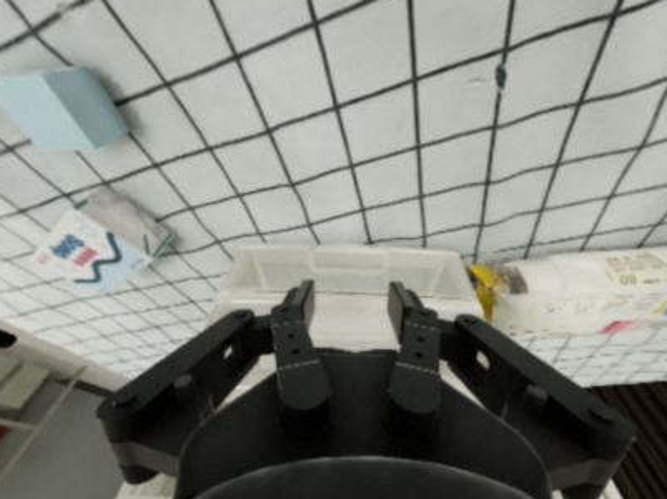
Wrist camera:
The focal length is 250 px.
Depth comparison between the white wipes package at x=631, y=296 and the light blue cube at x=65, y=120: which is farther? Reply in plain English. Answer: The farther one is the white wipes package.
Which one is deeper in the image, the spot at x=566, y=210 or the spot at x=180, y=429? Reply in plain English. Answer: Probably the spot at x=566, y=210.
Estimate the real-world distance between the light blue cube at x=65, y=120 and the white wipes package at x=631, y=296. Use inches. Reply in plain English. Answer: It comes to 15.9 in.
depth check: the spot at x=5, y=190 vs the spot at x=509, y=34, which is farther
Reply in plain English. Answer: The spot at x=5, y=190, I'd say.
